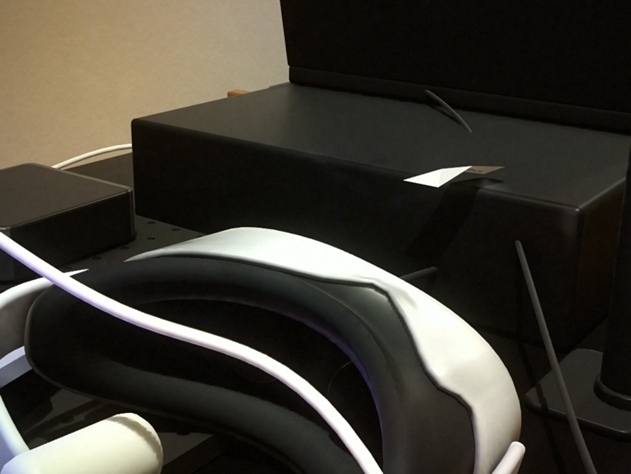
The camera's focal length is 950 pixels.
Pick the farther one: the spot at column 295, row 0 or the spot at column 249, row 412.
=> The spot at column 295, row 0 is the more distant one.
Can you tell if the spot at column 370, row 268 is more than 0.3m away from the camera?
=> Yes
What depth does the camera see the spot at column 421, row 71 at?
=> Looks like 0.774m.
